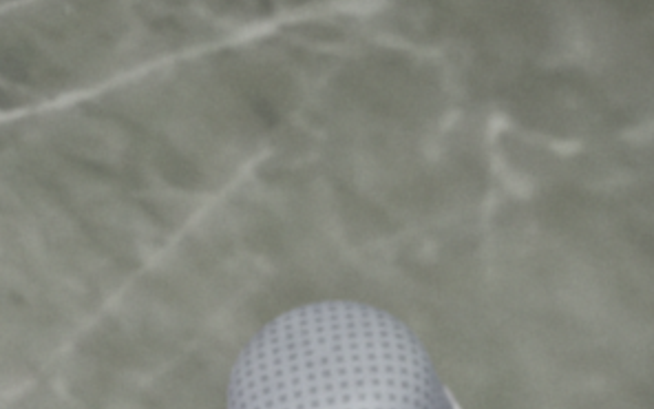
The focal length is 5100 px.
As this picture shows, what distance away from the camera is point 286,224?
4.296 feet

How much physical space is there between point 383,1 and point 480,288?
0.271 ft

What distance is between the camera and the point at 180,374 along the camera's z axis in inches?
51.14

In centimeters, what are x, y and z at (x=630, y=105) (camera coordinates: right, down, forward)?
(7.8, -2.6, 131.2)

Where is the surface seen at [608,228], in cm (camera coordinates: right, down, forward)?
(7.2, 0.6, 130.2)

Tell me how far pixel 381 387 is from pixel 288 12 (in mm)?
362

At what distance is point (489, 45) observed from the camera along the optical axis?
1.320 m

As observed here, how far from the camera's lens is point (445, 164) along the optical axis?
4.301 feet

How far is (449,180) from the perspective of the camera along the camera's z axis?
1310mm

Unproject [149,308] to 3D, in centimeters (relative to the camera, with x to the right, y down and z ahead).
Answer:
(-4.6, 2.7, 130.5)

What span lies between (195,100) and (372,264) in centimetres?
6.5

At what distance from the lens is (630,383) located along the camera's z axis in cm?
128.8

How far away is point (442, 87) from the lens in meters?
1.318

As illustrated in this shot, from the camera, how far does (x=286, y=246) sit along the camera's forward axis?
130.7cm

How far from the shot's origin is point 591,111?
4.305ft
